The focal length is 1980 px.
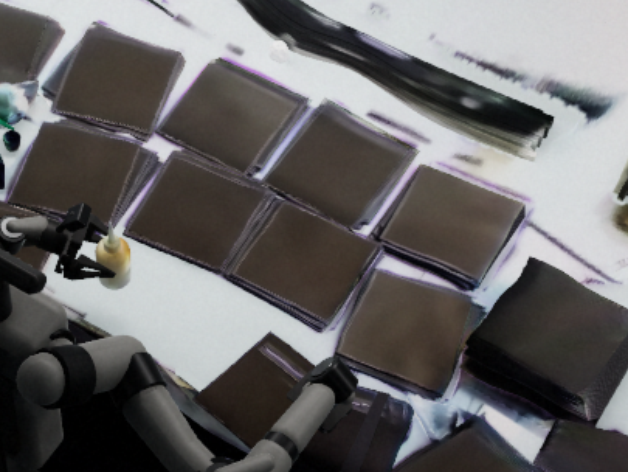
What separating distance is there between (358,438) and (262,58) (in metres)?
0.882

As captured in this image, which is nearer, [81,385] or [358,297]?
[81,385]

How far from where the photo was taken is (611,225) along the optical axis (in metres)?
3.809

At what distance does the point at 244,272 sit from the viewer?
3.687 m

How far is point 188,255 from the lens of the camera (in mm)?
3709

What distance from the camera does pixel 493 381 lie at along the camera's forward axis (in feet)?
11.807

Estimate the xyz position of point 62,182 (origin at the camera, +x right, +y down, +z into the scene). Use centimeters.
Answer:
(-48.0, -10.2, 379.0)

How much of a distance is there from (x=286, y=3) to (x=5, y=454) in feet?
3.790

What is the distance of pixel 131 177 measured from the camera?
12.500 ft

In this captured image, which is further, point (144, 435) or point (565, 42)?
point (565, 42)

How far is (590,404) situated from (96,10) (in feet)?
4.308

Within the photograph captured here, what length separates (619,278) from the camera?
147.35 inches

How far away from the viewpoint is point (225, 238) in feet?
12.260

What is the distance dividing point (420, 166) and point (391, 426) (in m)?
0.578

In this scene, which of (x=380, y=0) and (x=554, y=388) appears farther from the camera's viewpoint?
(x=380, y=0)

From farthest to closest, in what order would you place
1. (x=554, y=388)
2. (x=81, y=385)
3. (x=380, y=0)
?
(x=380, y=0) > (x=554, y=388) > (x=81, y=385)

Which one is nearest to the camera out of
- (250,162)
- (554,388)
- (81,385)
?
(81,385)

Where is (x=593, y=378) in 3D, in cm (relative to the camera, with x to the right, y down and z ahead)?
(49.5, 25.2, 350.3)

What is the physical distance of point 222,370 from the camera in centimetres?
358.9

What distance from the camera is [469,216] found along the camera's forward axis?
3787mm

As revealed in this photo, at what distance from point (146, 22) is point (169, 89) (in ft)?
0.591

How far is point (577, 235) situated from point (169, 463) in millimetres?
1069

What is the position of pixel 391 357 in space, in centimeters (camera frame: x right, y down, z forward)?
(14.1, 22.2, 360.7)
